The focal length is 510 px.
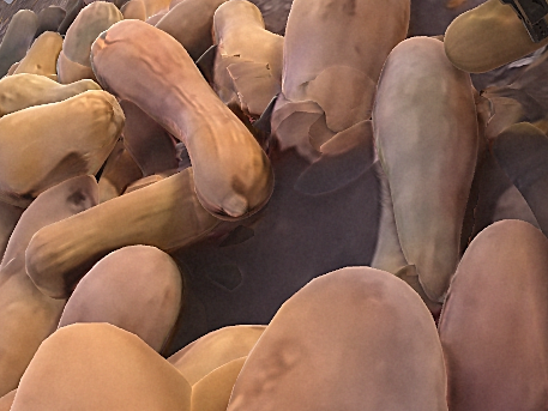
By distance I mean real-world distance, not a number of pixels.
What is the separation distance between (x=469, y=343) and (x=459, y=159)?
0.187m

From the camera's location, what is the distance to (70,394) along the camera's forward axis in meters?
0.319

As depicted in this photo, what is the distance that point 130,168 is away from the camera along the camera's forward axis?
77.5 cm

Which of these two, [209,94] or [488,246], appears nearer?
[488,246]

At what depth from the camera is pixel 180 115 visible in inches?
26.85

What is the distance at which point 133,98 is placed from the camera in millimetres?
744

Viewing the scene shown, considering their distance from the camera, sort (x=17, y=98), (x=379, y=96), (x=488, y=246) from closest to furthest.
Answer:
(x=488, y=246) < (x=379, y=96) < (x=17, y=98)

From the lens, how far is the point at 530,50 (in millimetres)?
470

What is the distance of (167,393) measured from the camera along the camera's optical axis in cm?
37.2

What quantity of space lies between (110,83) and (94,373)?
0.541m

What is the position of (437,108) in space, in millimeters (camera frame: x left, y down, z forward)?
(-160, -96, 475)

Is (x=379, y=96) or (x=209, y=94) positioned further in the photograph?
(x=209, y=94)

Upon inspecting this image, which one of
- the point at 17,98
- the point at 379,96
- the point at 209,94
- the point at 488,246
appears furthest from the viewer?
the point at 17,98

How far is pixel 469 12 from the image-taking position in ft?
1.558

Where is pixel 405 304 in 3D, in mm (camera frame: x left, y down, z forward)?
(-92, 70, 343)

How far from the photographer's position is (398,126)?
494 mm

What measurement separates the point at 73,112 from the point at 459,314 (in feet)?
1.812

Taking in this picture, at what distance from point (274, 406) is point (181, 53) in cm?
59.2

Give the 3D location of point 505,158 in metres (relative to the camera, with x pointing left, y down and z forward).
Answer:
(-0.228, -0.046, 0.464)

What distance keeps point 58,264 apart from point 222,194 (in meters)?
0.241

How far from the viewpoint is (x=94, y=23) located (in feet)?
2.882

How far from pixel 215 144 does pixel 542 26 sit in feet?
1.246
